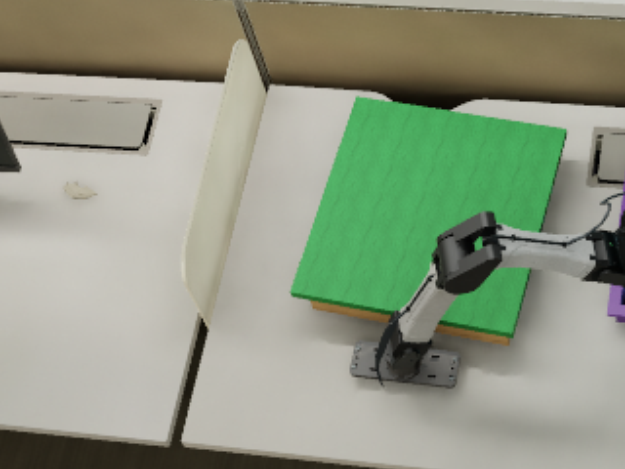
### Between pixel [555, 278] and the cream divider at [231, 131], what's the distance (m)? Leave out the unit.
0.70

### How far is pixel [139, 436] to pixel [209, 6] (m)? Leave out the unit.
0.85

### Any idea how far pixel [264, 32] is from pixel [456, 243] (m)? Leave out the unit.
0.81

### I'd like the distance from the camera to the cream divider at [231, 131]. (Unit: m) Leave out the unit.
3.26

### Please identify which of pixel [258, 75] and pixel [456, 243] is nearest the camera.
pixel [456, 243]

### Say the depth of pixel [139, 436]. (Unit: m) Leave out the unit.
3.11

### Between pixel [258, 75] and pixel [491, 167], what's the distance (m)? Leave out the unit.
0.57

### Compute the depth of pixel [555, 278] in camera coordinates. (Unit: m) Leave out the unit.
3.10

